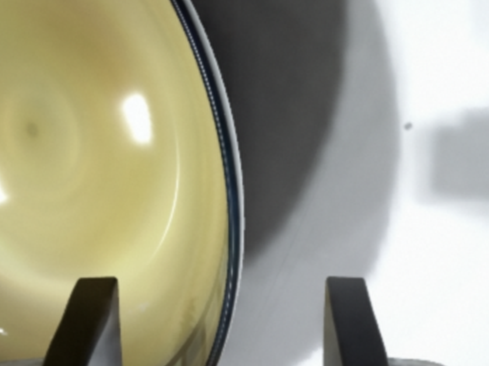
end effector move to the spot at (265, 359) (L/R, U/D, F/B) = 1.1 cm right, 6.6 cm down, 10.2 cm forward.
the spot at (335, 206) lateral offset from jaws = 3.0 cm right.
the spot at (171, 157) position wrt fingertips = 1.7 cm left, 0.1 cm up, 9.8 cm forward.
